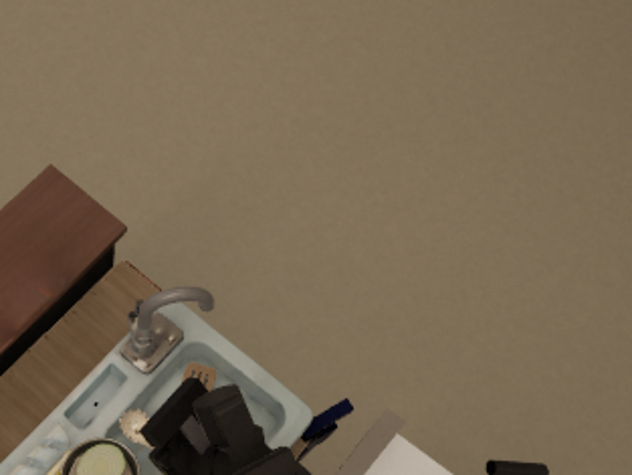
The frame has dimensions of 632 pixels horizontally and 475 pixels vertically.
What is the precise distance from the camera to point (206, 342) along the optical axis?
1.284 metres

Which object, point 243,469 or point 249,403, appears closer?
point 243,469

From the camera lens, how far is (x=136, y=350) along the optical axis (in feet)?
4.017

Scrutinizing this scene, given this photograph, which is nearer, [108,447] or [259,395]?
[108,447]

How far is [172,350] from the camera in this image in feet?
4.149

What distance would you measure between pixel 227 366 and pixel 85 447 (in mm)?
230

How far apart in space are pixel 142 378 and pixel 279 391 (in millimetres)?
187

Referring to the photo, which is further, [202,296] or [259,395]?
[259,395]

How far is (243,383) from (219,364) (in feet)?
0.141

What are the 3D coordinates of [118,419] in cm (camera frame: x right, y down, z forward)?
(-25.9, 24.0, 121.2)

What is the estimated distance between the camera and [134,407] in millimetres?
1246

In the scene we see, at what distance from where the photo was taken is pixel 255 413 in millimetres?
1312

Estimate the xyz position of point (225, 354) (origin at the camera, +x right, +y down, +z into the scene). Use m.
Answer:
(-0.124, 0.162, 1.281)

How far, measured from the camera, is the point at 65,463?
113.3 cm

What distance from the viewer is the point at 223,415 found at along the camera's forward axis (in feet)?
3.335

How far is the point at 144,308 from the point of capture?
1.117 metres

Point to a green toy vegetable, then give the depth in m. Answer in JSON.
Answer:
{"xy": [101, 465], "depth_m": 1.136}

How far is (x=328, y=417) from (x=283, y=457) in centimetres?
33.2
